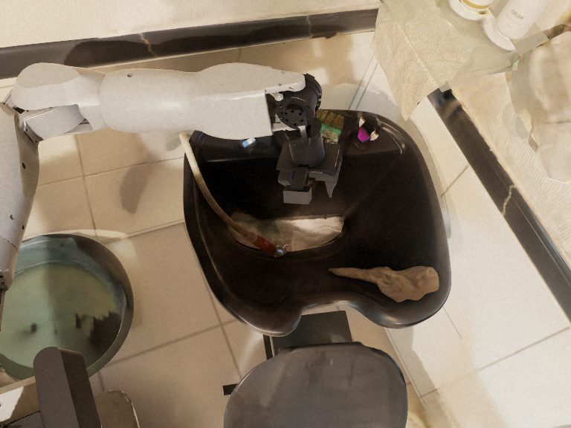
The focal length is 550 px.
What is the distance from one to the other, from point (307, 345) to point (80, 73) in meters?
0.70

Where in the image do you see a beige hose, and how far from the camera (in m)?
[206, 194], 1.146 m

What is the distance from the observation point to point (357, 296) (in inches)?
43.84

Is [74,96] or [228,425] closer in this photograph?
[74,96]

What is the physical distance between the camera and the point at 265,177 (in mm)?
1303

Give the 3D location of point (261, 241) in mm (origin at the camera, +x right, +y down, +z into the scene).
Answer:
(-56, 63, 1285)

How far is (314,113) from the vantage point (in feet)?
2.77

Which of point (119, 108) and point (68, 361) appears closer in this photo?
point (68, 361)

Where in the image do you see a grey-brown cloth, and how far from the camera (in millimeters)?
(415, 288), 1123 millimeters

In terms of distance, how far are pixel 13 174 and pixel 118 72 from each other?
9.07 inches

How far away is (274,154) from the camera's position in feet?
4.08

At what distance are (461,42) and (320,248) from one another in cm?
62.7

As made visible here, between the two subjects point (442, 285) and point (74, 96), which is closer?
point (74, 96)

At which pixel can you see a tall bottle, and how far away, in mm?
(523,12), 936 mm

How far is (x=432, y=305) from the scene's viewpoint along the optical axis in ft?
3.51

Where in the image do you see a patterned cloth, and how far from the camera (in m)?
(446, 39), 0.959 m

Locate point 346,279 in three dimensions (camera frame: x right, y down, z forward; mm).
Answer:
(138, 146, 1235)

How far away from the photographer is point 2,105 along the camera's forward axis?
0.91 m

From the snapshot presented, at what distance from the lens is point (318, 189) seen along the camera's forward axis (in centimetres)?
137.9

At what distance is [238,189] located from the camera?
131.3 cm

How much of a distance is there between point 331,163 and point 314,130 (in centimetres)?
7.1
